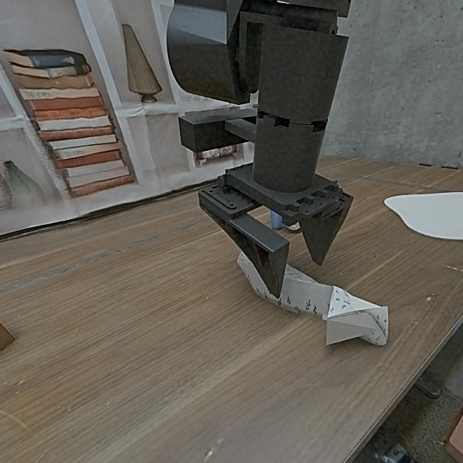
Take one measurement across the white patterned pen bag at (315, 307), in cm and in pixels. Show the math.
Physical size ≈ 16.7 cm
Endpoints: (248, 279), (387, 338)
Size in the image = sqrt((387 - 248)^2 + (338 - 279)^2) = 151 px
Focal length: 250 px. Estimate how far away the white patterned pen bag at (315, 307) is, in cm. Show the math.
Distance from the camera = focal length * physical size / size in the image = 250 * 16.7 / 151 = 27.6 cm
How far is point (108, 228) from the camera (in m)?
0.564
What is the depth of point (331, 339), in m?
0.230
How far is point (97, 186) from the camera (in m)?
0.600
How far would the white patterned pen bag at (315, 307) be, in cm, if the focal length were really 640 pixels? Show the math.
Distance from the camera = focal length * physical size / size in the image = 640 * 16.7 / 151 = 70.8 cm
